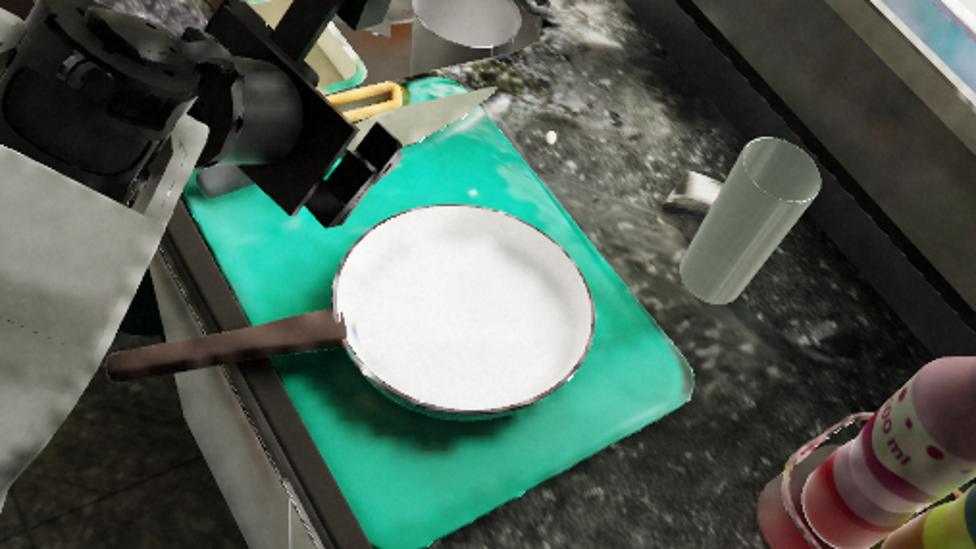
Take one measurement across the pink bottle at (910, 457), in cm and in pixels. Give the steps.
Actual size ≈ 6.7 cm
Edges: (871, 416), (946, 495)
Apparent size = √((946 - 871)² + (495 - 416)²) = 109 px
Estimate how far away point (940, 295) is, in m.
0.787
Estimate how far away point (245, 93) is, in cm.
44.0
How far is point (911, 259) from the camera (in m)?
0.802
